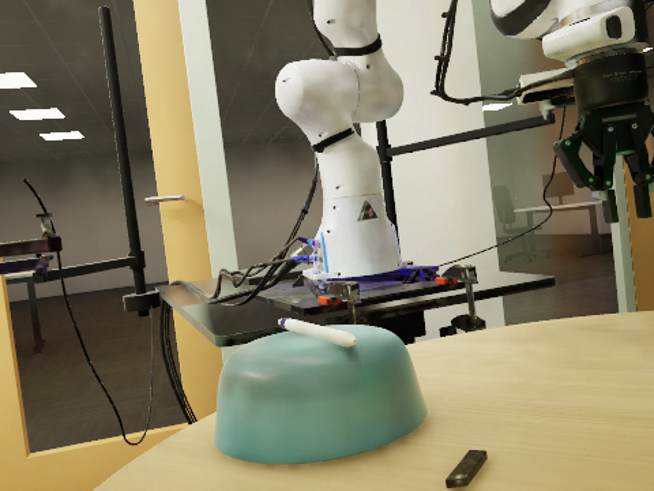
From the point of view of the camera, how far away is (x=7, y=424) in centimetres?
196.1

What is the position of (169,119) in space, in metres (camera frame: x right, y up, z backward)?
(-0.524, 0.421, -2.064)

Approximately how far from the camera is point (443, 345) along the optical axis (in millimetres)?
707

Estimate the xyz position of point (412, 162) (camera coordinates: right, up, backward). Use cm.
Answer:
(32.9, 31.8, -234.2)

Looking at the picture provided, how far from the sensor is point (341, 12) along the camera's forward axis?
1.030m

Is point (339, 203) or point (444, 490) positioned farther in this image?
point (339, 203)

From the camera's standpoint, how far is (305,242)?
1111mm

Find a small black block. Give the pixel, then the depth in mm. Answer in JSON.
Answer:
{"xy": [473, 461], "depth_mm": 366}

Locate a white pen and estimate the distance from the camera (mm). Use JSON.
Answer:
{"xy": [345, 340], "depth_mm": 433}

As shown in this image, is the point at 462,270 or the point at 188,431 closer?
the point at 188,431

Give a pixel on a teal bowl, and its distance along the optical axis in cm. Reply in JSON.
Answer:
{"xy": [365, 408], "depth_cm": 42.0}

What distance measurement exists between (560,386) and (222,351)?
171.7cm

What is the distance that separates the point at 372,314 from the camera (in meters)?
0.924

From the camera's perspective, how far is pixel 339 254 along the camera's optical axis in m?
1.075

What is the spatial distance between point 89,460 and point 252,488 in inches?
73.67

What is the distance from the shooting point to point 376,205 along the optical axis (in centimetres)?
108.6

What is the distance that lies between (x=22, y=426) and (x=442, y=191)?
5.456 feet

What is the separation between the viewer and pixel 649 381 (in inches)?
19.26

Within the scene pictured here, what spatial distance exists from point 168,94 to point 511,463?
6.293ft

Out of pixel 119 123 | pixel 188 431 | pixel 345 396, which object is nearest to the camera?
pixel 345 396
